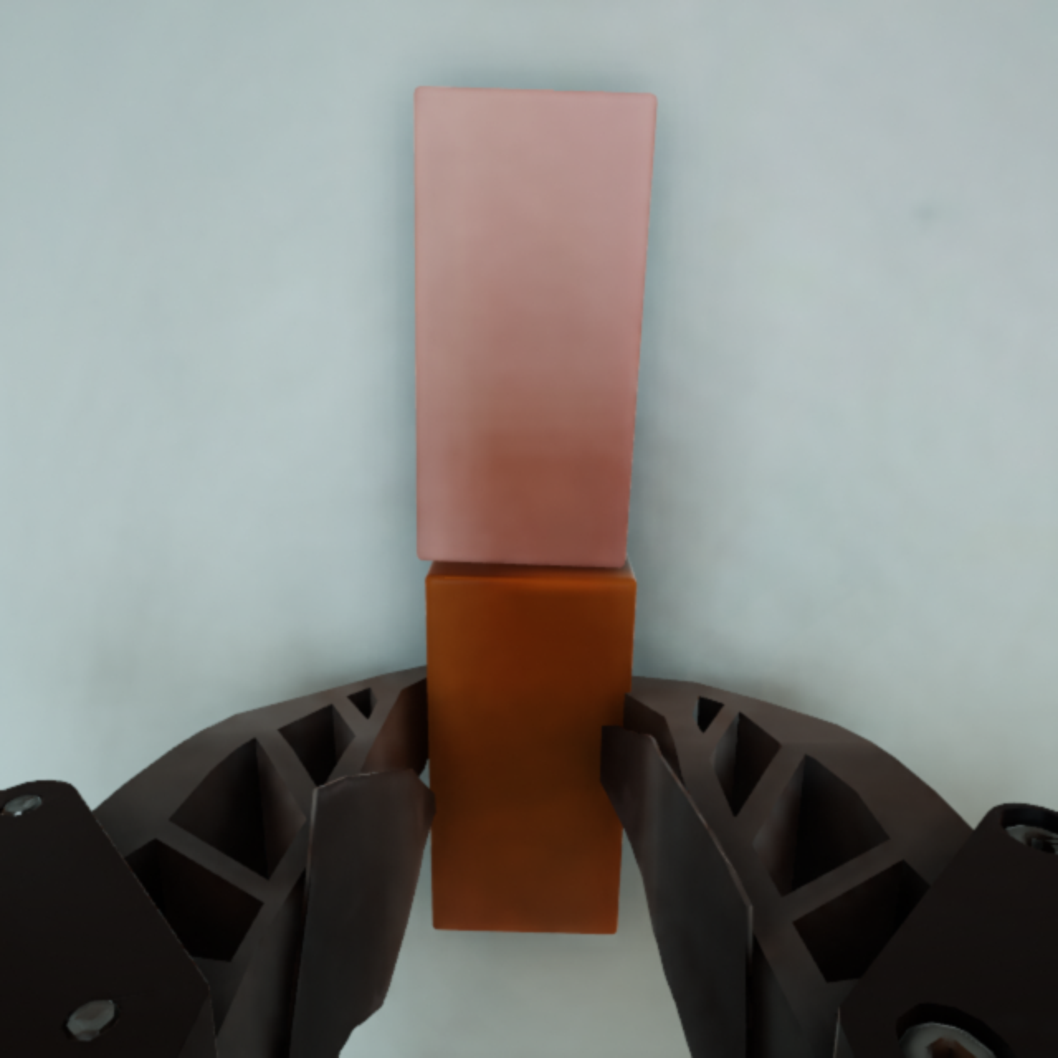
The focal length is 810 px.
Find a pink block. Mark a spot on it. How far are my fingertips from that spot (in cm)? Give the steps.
Where the fingertips would meet: pixel (529, 721), depth ≈ 12.3 cm
Pink block: pixel (509, 230), depth ≈ 9.3 cm
Forward = object depth − fingertip depth = 9.3 − 12.3 = -3.0 cm
Right of the fingertips ≈ -0.2 cm
Down from the fingertips ≈ -6.4 cm
Total distance = √(forward² + right² + down²) = √((-3.0)² + (-0.2)² + (-6.4)²) = 7.1 cm
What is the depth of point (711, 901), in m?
0.07
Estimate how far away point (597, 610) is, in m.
0.10
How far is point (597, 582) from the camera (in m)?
0.10
